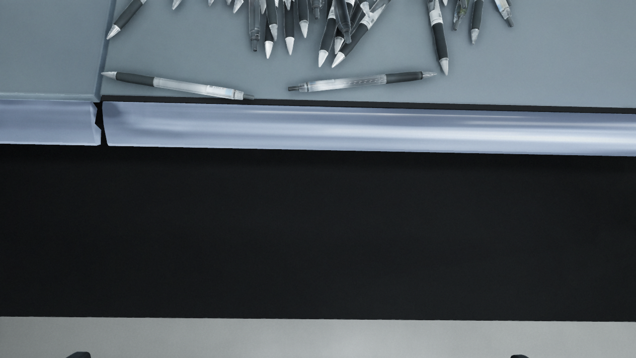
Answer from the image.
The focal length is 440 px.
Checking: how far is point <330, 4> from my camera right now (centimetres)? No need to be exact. Roughly 44cm.
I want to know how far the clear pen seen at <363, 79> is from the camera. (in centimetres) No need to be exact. Close to 41cm.
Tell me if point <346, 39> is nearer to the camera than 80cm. yep
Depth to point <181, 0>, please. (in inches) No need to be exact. Depth: 17in.
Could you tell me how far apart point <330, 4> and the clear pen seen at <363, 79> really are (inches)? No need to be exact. About 3in.
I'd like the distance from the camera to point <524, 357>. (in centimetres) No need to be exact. Point <524, 357> sits about 10cm away.
